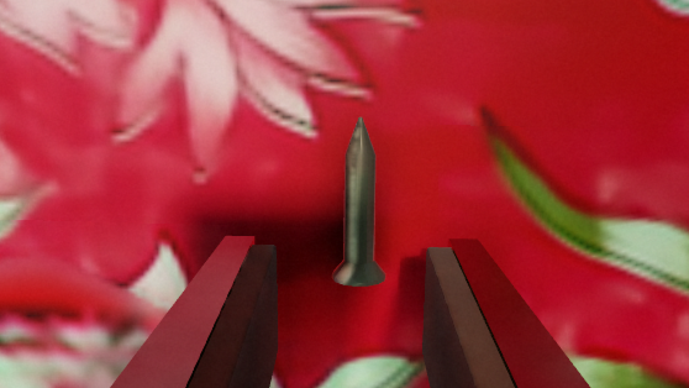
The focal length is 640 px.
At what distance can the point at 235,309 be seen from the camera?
0.206ft

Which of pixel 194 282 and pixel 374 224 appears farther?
pixel 374 224

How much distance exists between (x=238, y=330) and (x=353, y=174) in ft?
0.126

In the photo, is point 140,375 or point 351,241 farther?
point 351,241

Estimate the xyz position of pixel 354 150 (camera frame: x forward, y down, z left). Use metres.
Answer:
(0.092, -0.006, -0.002)

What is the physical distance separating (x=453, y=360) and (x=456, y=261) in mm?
18

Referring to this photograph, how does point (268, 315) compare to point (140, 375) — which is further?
point (268, 315)

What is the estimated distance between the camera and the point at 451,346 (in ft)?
0.202

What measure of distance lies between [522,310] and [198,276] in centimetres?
3.4

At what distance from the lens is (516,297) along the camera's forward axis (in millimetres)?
65

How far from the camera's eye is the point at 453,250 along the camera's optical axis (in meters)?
0.079

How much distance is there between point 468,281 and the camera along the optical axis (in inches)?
2.73

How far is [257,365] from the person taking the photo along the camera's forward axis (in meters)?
0.066

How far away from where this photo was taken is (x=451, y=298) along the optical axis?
0.217 feet

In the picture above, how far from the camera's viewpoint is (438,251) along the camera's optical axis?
0.262ft

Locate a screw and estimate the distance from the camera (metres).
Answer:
(362, 152), 0.092 metres

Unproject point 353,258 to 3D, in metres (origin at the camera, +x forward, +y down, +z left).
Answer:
(0.095, 0.010, -0.001)

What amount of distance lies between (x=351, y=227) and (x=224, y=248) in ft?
0.072
